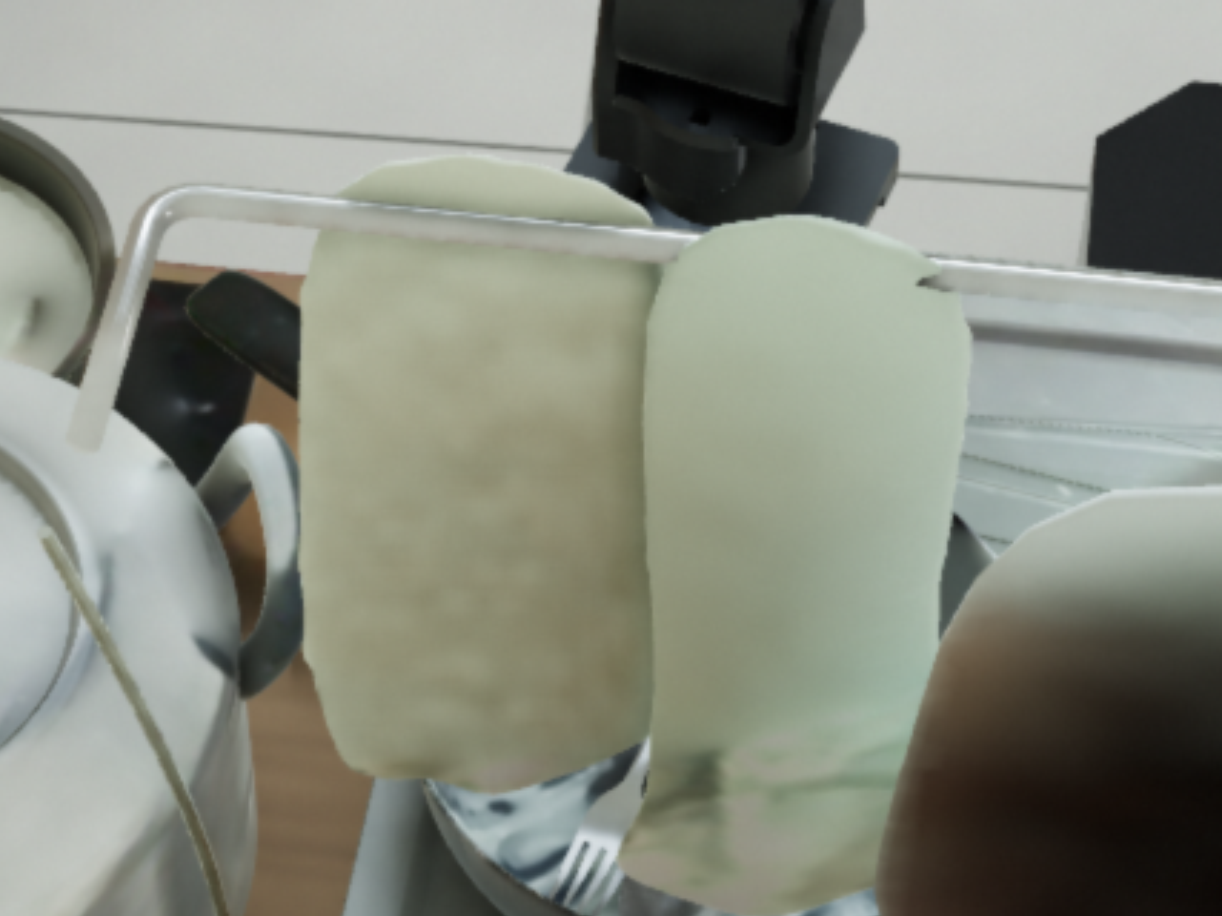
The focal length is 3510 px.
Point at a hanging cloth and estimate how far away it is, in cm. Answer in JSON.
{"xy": [839, 447], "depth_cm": 91.5}
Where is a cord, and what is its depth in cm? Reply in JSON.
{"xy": [173, 768], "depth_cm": 94.6}
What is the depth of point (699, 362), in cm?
89.9
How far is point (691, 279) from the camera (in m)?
0.876
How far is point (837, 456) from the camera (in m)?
0.917
